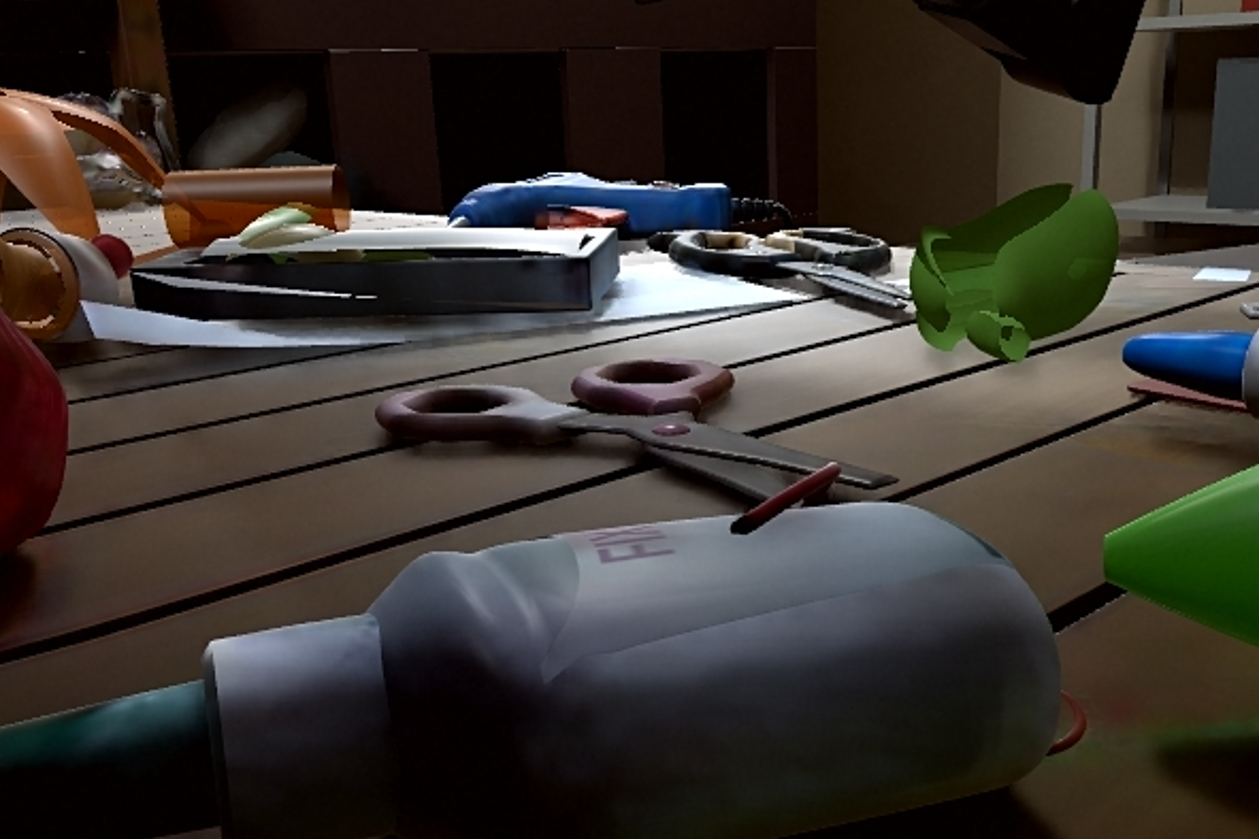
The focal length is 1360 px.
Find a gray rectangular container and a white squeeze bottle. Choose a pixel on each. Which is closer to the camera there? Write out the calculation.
Gray rectangular container: at (437, 288), depth ≈ 42.1 cm
White squeeze bottle: at (652, 652), depth ≈ 11.5 cm
Comparison: 11.5 < 42.1
Closer to the camera: white squeeze bottle
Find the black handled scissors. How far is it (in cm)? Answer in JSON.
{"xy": [810, 256], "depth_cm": 51.7}
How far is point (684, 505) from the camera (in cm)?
23.8
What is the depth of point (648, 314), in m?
0.427
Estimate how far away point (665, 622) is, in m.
0.117
